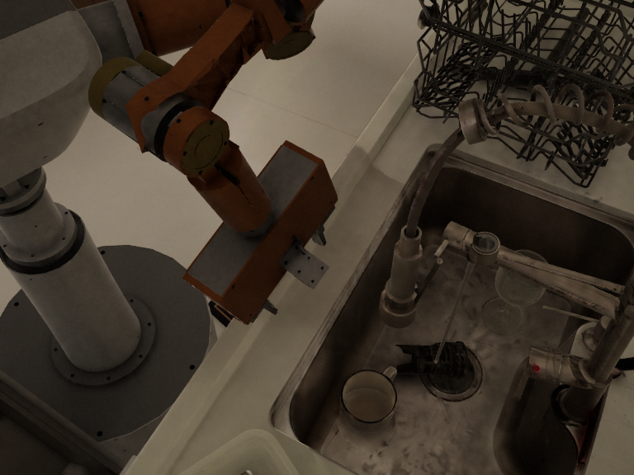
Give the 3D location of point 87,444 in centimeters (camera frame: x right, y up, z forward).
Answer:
(-47.8, -43.1, 129.8)

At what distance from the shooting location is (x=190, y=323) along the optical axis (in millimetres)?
1557

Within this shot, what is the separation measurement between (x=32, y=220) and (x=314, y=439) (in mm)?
616

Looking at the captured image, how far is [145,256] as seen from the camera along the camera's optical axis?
167.6 cm

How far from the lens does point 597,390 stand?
81.8 centimetres

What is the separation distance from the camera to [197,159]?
1.385ft

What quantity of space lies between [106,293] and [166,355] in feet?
0.877

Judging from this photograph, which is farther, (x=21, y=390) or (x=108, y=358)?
(x=108, y=358)

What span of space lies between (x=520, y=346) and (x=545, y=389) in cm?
18.5

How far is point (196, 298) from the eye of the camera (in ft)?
5.248

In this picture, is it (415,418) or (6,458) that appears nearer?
(415,418)

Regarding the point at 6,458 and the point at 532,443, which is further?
the point at 6,458

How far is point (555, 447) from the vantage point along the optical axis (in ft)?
3.037

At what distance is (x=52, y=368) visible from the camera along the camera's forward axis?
1488mm

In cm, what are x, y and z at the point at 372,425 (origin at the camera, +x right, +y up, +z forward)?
(9.2, -31.0, 102.2)

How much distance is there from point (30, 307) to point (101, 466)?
1.707ft

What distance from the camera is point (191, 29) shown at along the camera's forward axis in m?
0.831
